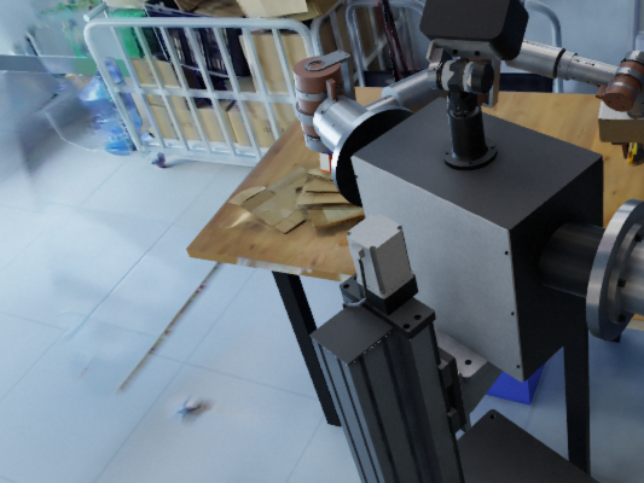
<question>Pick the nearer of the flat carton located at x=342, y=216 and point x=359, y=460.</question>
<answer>Point x=359, y=460.</answer>
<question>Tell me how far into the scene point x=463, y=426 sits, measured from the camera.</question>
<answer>~1.15 metres.</answer>
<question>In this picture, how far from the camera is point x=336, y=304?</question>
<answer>~2.77 metres.</answer>
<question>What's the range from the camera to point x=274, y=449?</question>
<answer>~2.34 metres.</answer>
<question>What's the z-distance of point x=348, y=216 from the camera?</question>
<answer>~1.80 metres.</answer>
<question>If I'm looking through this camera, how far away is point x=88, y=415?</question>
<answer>~2.63 metres.</answer>
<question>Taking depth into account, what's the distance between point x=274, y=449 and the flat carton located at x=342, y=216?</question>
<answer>~0.90 metres.</answer>
